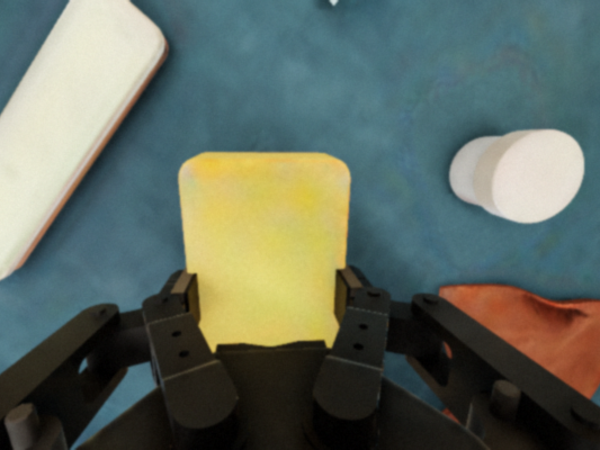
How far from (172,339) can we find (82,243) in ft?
0.608

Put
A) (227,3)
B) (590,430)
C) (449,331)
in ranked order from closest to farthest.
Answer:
(590,430) < (449,331) < (227,3)

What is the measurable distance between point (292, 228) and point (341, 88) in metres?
0.124

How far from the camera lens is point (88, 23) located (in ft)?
0.527

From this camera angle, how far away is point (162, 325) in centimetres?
8.2

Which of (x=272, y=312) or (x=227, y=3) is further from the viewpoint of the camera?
(x=227, y=3)

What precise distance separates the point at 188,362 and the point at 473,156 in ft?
0.686

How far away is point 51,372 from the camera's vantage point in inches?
2.76

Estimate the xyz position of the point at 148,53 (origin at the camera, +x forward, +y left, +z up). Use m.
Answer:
(0.168, 0.086, 0.097)

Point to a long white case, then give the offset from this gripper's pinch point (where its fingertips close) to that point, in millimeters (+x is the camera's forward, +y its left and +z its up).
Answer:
(42, 142), offset (20, 138, 76)

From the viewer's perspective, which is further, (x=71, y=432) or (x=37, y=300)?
(x=37, y=300)

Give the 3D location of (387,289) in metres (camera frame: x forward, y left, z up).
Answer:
(0.251, -0.069, -0.052)

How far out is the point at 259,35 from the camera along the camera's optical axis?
0.192 m

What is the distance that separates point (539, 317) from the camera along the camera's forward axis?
0.852 feet

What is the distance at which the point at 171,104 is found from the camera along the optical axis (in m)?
0.196

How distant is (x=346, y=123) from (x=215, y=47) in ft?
0.318

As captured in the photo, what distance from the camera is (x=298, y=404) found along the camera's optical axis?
66 millimetres

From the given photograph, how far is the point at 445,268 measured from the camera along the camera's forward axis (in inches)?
9.91
